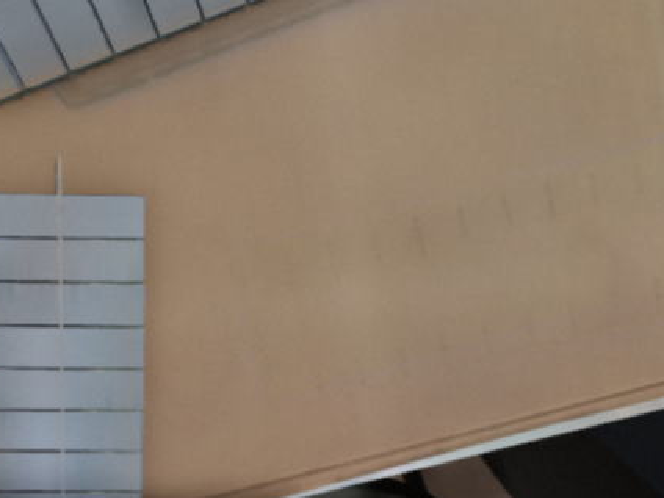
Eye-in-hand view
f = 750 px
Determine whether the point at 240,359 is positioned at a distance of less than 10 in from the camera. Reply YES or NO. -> YES.
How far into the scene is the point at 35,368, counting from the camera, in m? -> It's 0.173 m away.
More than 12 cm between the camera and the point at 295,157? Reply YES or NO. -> YES.
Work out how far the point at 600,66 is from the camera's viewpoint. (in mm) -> Estimated at 184 mm.
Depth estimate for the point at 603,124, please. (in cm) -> Approximately 18.8 cm.
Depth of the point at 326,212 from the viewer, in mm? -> 180 mm.
